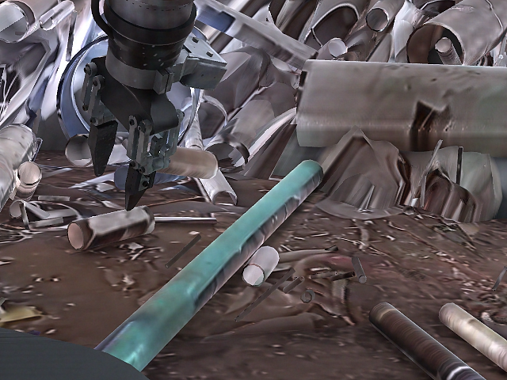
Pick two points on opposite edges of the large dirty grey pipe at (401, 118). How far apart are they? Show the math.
Actual size: about 9.3 cm
Opposite edges: (400, 150), (404, 63)
Apparent size = sqrt((404 - 400)^2 + (150 - 63)^2) = 87 px
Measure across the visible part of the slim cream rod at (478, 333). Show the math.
Actual size: about 1.8 cm
Opposite edges: (470, 344), (485, 325)
Apparent size = sqrt((485 - 470)^2 + (344 - 325)^2) = 24 px
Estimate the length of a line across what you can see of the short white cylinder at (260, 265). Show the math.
Actual size: about 2.1 cm
Opposite edges: (250, 258), (270, 273)
Apparent size = sqrt((270 - 250)^2 + (273 - 258)^2) = 25 px
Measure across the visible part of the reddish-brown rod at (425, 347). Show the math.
Actual size: about 2.2 cm
Opposite edges: (414, 362), (433, 338)
Apparent size = sqrt((433 - 414)^2 + (362 - 338)^2) = 31 px
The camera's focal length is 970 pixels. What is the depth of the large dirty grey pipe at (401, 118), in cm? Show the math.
Depth = focal length * actual size / apparent size = 970 * 9.3 / 87 = 103.7 cm
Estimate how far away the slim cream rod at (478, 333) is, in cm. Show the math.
Depth = focal length * actual size / apparent size = 970 * 1.8 / 24 = 72.8 cm
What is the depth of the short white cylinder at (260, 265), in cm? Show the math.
Depth = focal length * actual size / apparent size = 970 * 2.1 / 25 = 81.5 cm
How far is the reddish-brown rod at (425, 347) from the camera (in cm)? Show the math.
Depth = focal length * actual size / apparent size = 970 * 2.2 / 31 = 68.8 cm
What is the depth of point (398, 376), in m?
0.667
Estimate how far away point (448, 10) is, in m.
1.237
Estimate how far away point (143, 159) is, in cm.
77.1
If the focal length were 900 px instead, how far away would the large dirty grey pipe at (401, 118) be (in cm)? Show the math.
Depth = focal length * actual size / apparent size = 900 * 9.3 / 87 = 96.2 cm
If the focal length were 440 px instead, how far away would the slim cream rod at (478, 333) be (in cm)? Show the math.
Depth = focal length * actual size / apparent size = 440 * 1.8 / 24 = 33.0 cm
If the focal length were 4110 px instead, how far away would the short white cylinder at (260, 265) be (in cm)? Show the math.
Depth = focal length * actual size / apparent size = 4110 * 2.1 / 25 = 345.2 cm
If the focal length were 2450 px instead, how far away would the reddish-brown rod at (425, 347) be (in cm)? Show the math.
Depth = focal length * actual size / apparent size = 2450 * 2.2 / 31 = 173.9 cm
